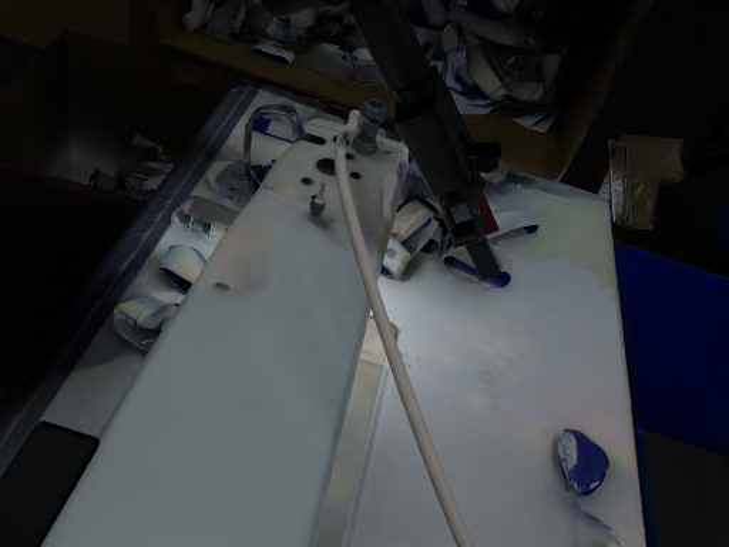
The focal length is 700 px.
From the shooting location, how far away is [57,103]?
1342 mm

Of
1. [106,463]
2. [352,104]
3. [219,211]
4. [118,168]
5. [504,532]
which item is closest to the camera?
[106,463]

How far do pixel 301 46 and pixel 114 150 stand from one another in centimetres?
56.0

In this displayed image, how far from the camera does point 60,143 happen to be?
55.45 inches

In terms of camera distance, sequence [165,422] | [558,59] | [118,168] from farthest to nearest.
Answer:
1. [118,168]
2. [558,59]
3. [165,422]

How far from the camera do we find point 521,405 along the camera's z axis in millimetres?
714

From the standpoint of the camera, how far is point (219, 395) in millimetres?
346

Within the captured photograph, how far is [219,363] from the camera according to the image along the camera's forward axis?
14.15 inches

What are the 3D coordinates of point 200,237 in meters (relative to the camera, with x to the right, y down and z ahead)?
(-0.180, -0.040, 0.771)

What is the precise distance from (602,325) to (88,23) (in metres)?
1.927

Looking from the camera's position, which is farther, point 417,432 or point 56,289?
point 56,289

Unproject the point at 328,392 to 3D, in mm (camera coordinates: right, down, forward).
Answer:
(-19, 61, 363)

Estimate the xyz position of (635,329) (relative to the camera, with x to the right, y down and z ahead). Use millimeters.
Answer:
(414, 86, 1077)

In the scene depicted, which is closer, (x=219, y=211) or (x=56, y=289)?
(x=219, y=211)

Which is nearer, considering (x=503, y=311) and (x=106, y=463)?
(x=106, y=463)

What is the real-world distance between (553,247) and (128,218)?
598 millimetres

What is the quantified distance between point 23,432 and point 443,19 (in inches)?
33.38

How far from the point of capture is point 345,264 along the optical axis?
437 millimetres

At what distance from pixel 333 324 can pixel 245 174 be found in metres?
0.166

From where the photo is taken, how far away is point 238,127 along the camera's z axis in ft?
3.064

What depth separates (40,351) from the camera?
0.644m

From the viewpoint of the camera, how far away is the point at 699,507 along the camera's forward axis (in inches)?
42.11

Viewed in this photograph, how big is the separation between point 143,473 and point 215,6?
0.907m
